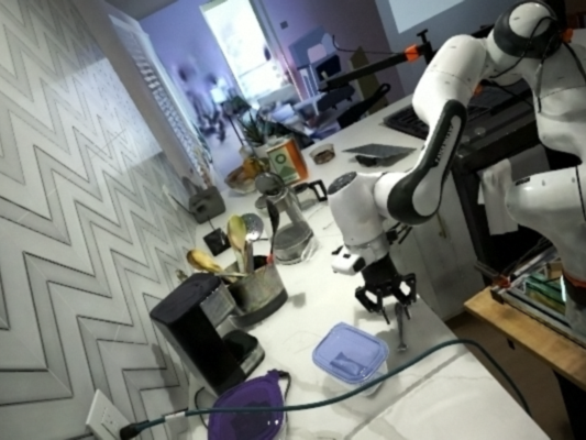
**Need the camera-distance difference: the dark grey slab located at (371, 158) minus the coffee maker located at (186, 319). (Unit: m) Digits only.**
0.87

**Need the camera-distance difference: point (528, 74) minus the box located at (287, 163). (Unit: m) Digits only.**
-1.17

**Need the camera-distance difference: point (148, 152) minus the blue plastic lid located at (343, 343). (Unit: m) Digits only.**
1.05

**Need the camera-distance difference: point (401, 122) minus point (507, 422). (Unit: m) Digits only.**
1.38

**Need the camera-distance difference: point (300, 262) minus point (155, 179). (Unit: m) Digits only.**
-0.42

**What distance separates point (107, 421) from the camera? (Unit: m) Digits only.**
0.68

